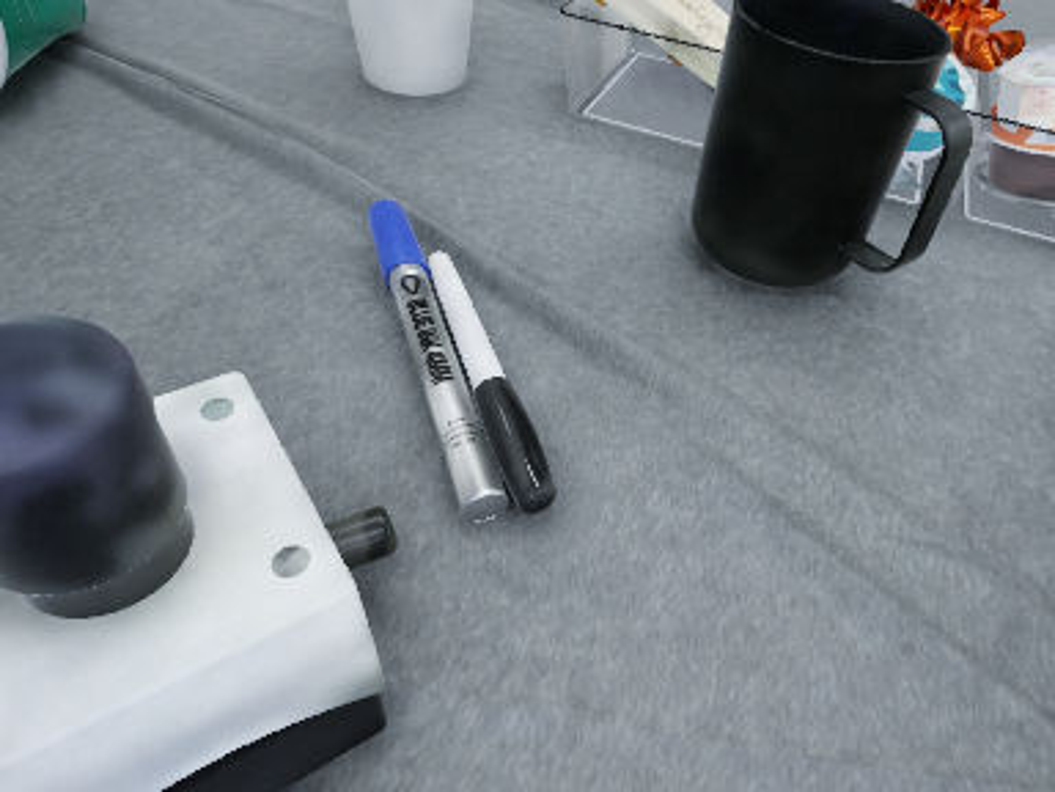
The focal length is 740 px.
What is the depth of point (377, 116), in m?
0.404
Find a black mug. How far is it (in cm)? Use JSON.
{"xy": [795, 122], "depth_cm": 26.7}
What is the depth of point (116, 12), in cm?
46.6
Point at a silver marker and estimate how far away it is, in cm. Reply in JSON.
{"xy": [468, 477], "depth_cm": 22.3}
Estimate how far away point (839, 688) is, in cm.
20.0
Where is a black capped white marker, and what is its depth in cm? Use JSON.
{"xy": [476, 353], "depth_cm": 26.3}
